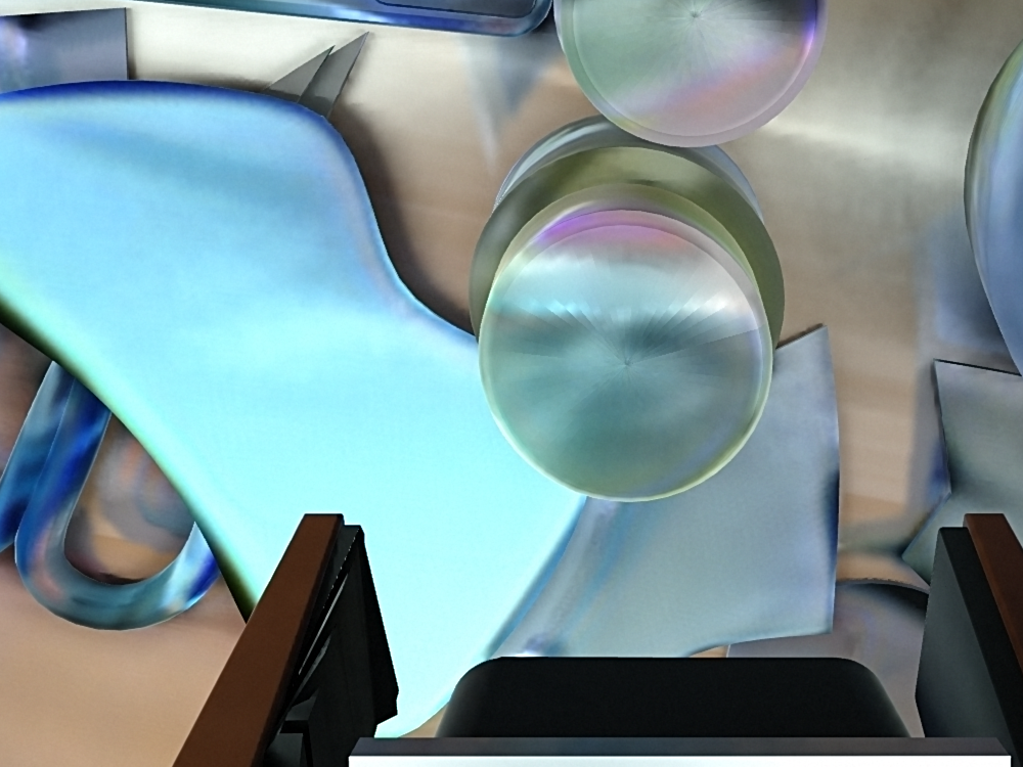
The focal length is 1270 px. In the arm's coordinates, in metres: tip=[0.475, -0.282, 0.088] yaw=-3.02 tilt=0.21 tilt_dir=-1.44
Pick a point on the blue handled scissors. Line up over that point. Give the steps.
Blue handled scissors: at (50, 425)
Spot straight below the gripper: (650, 434)
Gap right in the picture ≈ -0.129 m
Gap up in the picture ≈ -0.026 m
Picture right, in the arm's axes = (cos(yaw), sin(yaw)) = (cos(-3.02), sin(-3.02)) = (-0.993, -0.121)
Picture up, in the arm's axes = (-sin(yaw), cos(yaw)) = (0.121, -0.993)
Move = gap right × picture right + gap up × picture up = -0.129 × (-0.993, -0.121) + (-0.026) × (0.121, -0.993) = (0.125, 0.041) m
Target = tip + move = (0.475, -0.282) + (0.125, 0.041) = (0.600, -0.241) m
Distance to move = √(0.125² + 0.041²) = 0.132 m
Lined up before moving (within 0.02 m)? 0.132 ≥ 0.02, so no
